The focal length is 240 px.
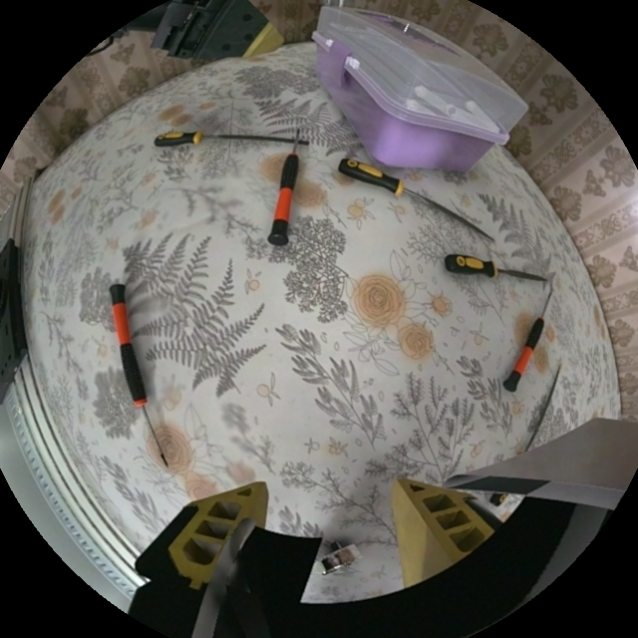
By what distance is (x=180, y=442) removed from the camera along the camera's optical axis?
14.0 centimetres

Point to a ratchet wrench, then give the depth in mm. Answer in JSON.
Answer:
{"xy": [337, 559], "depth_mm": 113}

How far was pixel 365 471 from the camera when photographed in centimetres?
15.0

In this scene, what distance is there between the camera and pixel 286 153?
19.2cm

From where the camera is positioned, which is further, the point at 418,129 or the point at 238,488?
the point at 418,129

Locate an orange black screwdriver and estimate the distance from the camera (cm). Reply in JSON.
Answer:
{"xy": [518, 371], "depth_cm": 16.3}

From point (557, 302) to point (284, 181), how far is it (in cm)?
34.3

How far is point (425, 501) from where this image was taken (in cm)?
7.2

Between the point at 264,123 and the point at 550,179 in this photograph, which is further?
the point at 550,179

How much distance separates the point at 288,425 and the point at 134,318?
0.144 meters

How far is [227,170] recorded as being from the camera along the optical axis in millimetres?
183

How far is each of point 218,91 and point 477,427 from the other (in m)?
0.495

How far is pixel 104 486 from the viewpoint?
11.9 centimetres

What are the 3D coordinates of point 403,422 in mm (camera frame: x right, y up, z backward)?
(62, -75, -159)

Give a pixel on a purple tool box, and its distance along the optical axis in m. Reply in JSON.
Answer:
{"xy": [443, 125], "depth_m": 0.133}

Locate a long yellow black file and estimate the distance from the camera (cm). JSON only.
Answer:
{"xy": [460, 265], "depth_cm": 17.2}

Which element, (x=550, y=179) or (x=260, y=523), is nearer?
(x=260, y=523)

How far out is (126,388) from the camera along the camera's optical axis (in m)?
0.141

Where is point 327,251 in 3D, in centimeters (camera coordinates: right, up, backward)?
(0.6, 5.0, -17.6)

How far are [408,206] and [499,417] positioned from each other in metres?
0.212

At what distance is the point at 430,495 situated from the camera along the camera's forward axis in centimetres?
7.1
